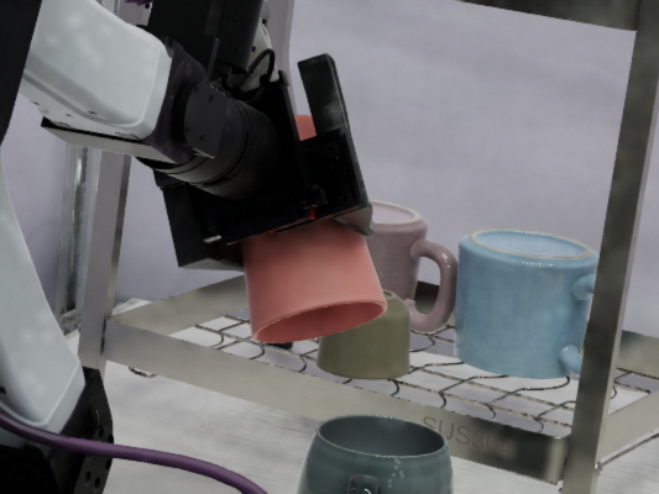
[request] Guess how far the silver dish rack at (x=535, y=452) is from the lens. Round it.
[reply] Roughly 1.5 m.
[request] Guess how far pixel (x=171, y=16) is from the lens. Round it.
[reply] Roughly 1.3 m.
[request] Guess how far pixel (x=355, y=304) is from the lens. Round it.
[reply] Roughly 1.5 m.
